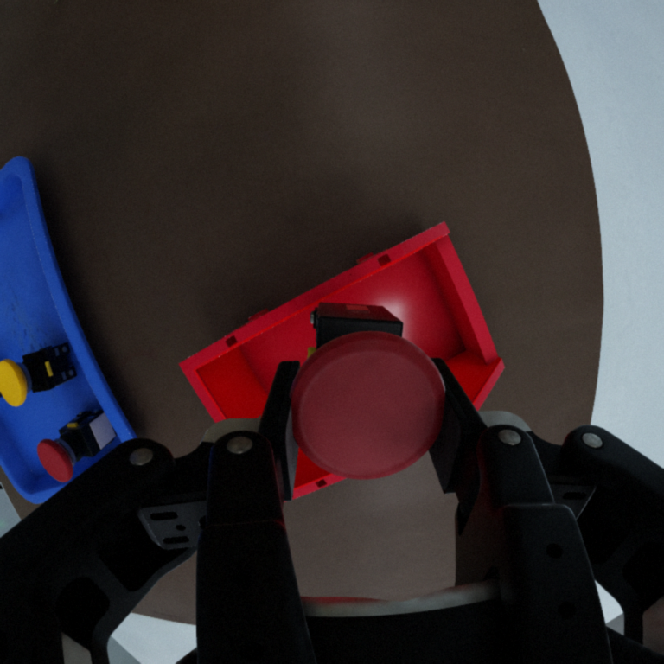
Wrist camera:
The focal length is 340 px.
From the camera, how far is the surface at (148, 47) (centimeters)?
I'd estimate 20.0 centimeters.
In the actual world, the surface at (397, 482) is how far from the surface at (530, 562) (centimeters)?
It comes to 27.8 centimeters.
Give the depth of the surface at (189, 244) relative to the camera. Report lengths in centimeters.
Around 24.0 centimeters.
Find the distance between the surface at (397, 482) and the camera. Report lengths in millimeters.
Around 282 millimeters.
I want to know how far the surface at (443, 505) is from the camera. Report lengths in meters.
Looks like 0.288 meters.
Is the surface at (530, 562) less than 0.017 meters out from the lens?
no
